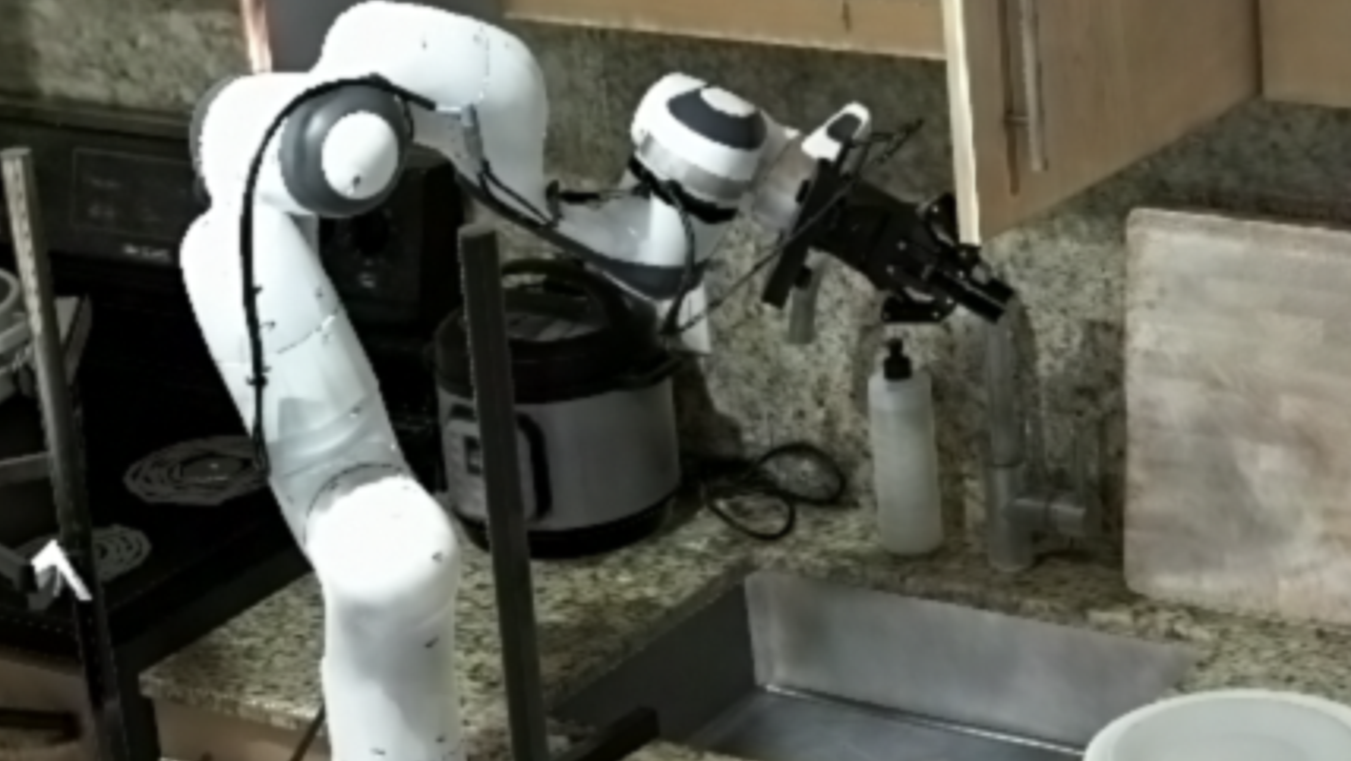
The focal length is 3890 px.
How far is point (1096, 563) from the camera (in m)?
3.79
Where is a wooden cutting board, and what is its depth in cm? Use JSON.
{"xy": [1242, 437], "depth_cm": 360.3}
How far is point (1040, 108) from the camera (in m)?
2.90
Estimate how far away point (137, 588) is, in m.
3.81
